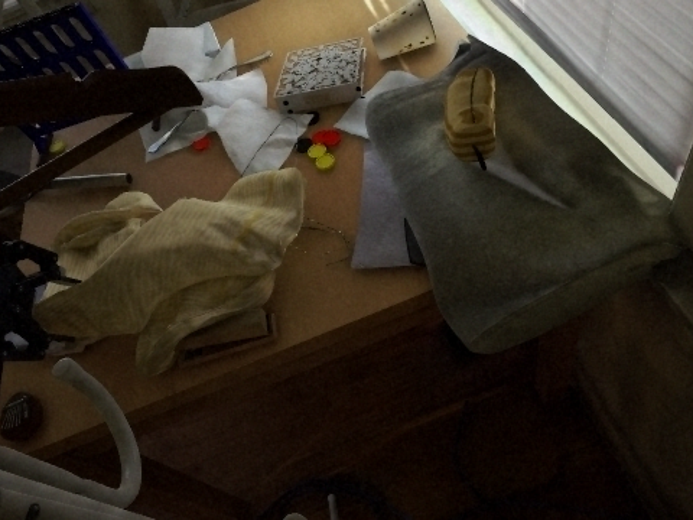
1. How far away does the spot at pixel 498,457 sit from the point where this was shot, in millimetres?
roughly 1240 millimeters
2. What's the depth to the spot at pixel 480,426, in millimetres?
roughly 1289 millimeters
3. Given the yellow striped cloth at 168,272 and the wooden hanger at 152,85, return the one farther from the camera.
the yellow striped cloth
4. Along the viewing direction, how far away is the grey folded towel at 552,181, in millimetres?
roughly 657 millimeters
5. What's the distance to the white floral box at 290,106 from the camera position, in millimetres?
roughly 954 millimeters
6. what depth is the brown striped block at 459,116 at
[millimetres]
roughly 643 millimeters
